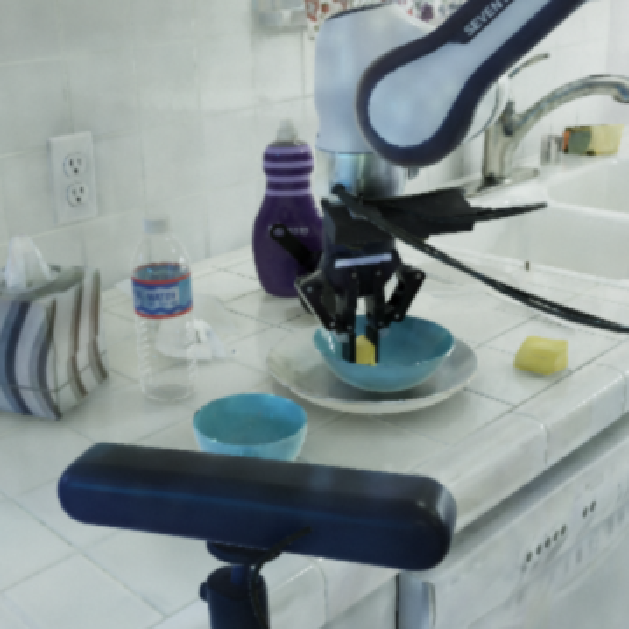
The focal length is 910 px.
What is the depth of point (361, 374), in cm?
90.6
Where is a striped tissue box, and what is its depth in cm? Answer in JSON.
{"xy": [35, 370], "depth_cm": 93.5}
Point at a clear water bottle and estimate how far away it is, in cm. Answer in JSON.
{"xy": [169, 354], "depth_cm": 94.6}
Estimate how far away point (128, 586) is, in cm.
68.2
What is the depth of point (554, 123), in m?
1.988
